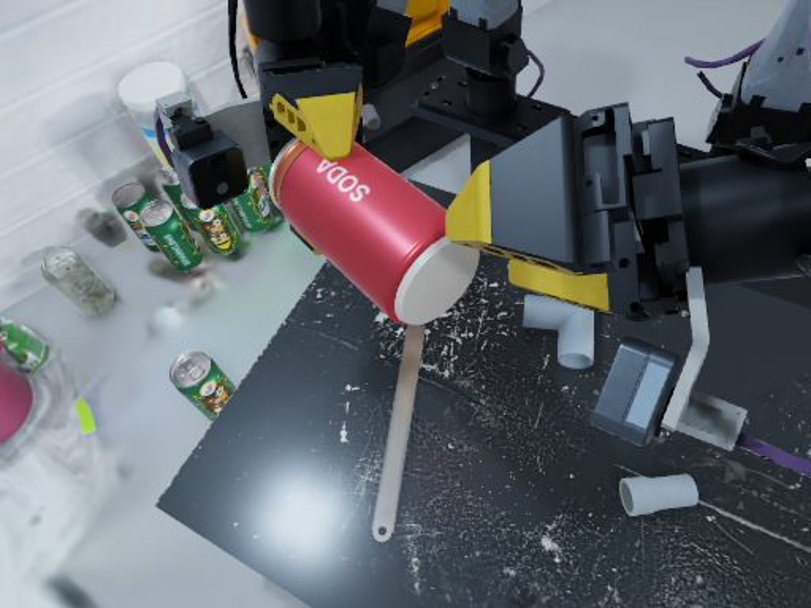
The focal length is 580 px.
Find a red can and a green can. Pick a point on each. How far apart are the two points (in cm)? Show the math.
Red can: at (382, 252), depth ~ 30.6 cm
Green can: at (178, 246), depth ~ 91.5 cm
Gap in the image plane ~ 35.3 cm
Depth gap = 91.5 - 30.6 = 60.9 cm
Distance = sqrt(gap in the image plane**2 + depth gap**2) = sqrt(35.3**2 + 60.9**2) = 70.4 cm
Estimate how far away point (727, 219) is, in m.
0.24
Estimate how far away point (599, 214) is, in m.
0.22
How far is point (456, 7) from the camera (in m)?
0.62
